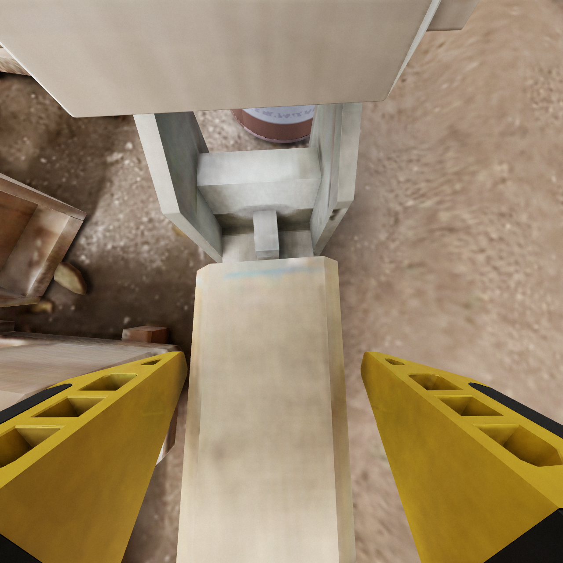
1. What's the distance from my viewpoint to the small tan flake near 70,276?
18.2 centimetres
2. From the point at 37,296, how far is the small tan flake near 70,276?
3.3 centimetres
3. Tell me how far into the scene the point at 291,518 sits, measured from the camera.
7.0 centimetres
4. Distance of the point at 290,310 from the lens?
8.4 centimetres
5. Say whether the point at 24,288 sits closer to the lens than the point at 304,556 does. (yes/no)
no
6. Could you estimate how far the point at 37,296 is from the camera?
18.0 centimetres
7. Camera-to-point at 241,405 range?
7.6 centimetres
